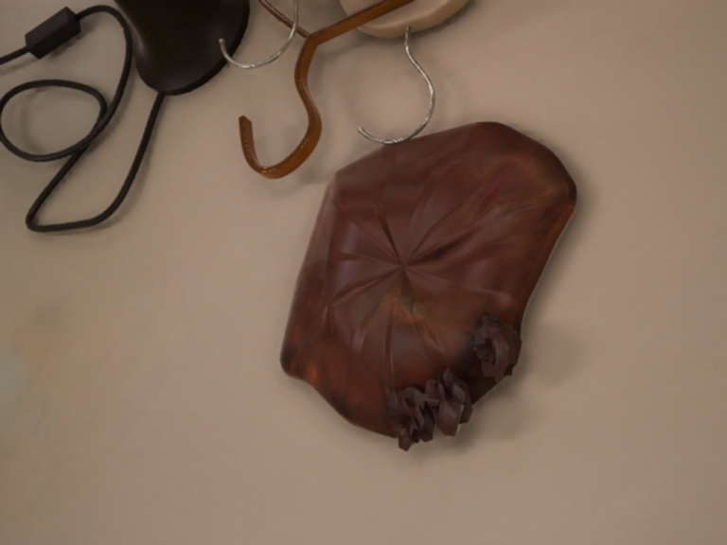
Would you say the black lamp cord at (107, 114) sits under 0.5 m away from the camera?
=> No.
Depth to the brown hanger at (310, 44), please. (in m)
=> 0.724 m.
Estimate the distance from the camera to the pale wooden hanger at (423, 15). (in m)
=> 0.694 m.
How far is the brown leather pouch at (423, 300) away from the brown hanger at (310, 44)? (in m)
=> 0.195 m.
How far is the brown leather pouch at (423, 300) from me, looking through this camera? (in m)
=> 0.607 m.
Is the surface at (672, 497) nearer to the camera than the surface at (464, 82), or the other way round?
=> The surface at (672, 497).
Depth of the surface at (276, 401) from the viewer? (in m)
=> 0.666 m.
